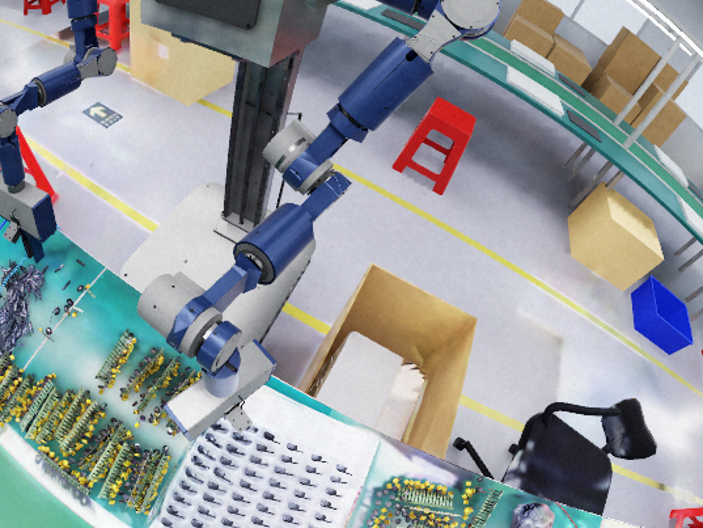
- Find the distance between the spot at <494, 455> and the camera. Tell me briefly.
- That's 1.51 m.
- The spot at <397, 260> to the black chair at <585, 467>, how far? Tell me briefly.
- That's roughly 1.30 m.
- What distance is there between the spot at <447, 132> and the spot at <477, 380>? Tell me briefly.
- 1.35 m or so.
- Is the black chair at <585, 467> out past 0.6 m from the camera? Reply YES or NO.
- YES
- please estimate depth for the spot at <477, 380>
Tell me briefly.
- 1.70 m from the camera.
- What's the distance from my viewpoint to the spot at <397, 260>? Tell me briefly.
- The spot at <397, 260> sits about 1.96 m away.
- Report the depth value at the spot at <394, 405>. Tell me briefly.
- The spot at <394, 405> sits about 1.13 m away.
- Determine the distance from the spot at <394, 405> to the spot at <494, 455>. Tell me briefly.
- It's about 0.76 m.
